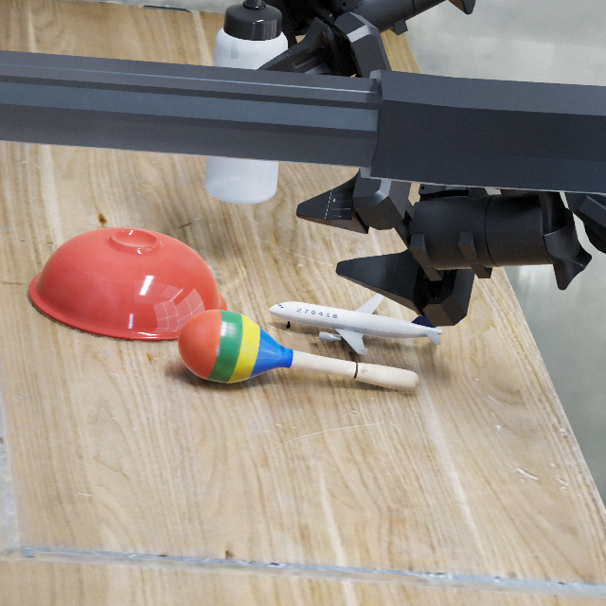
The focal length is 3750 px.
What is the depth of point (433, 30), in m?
3.873
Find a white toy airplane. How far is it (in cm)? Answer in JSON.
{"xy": [330, 317], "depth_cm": 308.4}
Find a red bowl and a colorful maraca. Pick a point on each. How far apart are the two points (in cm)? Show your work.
Red bowl: pixel (107, 281), depth ≈ 304.2 cm
Colorful maraca: pixel (221, 358), depth ≈ 294.8 cm
Gap across the image ≈ 11.1 cm
Depth gap = 304.2 - 294.8 = 9.4 cm
Total distance = √(gap across the image² + depth gap²) = √(11.1² + 9.4²) = 14.5 cm
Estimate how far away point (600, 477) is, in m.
4.076
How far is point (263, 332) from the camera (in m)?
2.971
